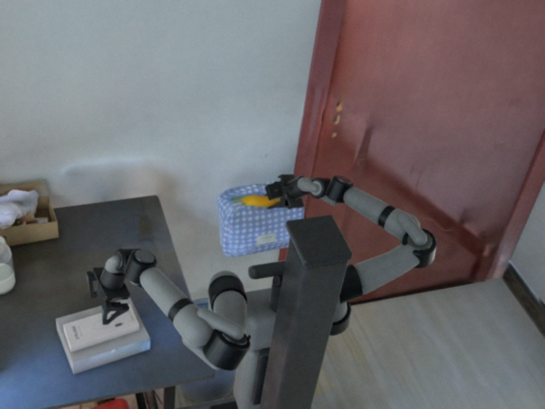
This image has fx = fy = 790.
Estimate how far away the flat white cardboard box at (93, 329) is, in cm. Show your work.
Actual span ≈ 17.9 cm
Opposite edges: (66, 338), (135, 316)
Span in the image = √((135 − 66)² + (338 − 316)²) = 72 px
Depth = focal length × actual span / span in the image = 790 × 17.9 / 72 = 196.4 cm
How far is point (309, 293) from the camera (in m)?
1.710
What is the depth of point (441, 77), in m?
2.556
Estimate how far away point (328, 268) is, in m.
1.674
